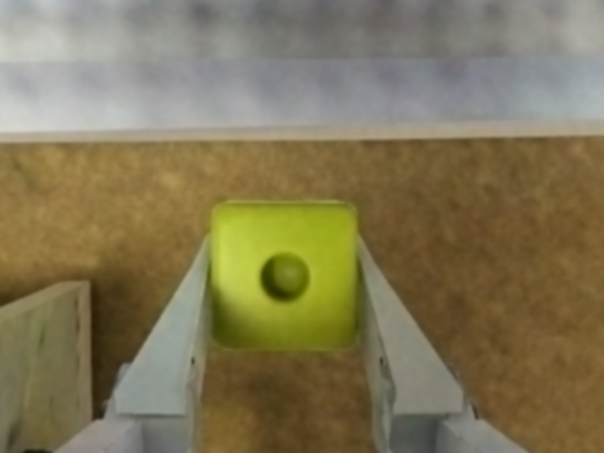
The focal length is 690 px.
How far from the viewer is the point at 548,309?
462 mm

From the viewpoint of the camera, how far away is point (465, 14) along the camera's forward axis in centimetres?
20.7

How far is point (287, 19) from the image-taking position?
203 millimetres

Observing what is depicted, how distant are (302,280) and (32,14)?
0.375 feet

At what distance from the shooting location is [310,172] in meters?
0.45

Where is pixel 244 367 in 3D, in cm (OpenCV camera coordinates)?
(-3.8, 9.2, 45.3)

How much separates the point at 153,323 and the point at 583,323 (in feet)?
0.92

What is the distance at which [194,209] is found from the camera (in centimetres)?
44.4

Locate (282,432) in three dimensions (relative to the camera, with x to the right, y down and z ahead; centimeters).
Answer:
(-1.4, 13.3, 45.7)

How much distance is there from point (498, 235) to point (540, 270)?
0.04m

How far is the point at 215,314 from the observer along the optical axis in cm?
16.1

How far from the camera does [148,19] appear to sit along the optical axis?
7.88 inches

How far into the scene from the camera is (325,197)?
449mm

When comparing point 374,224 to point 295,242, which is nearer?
point 295,242

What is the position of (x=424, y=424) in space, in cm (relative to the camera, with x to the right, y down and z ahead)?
(2.1, 3.4, 12.1)

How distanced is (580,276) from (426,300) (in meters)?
0.10

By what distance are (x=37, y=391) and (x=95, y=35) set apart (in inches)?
7.89

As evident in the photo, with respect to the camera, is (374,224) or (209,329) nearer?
(209,329)

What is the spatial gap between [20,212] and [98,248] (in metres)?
0.06

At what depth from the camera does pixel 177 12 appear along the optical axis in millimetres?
201
